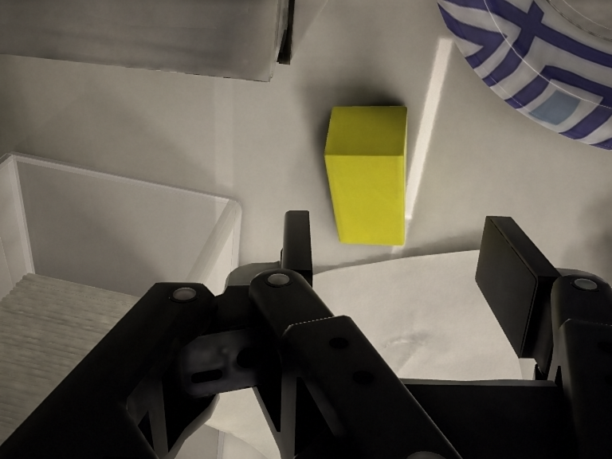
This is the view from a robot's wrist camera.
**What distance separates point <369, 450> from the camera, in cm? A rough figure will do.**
8

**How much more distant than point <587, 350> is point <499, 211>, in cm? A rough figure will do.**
16

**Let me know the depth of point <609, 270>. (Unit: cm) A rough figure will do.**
26

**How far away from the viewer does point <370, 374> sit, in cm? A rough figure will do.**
9

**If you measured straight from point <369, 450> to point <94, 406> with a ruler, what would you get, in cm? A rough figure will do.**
4

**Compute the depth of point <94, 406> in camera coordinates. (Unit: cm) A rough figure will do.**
9

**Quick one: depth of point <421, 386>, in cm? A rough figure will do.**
10

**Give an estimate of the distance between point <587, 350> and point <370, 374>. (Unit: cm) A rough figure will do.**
4

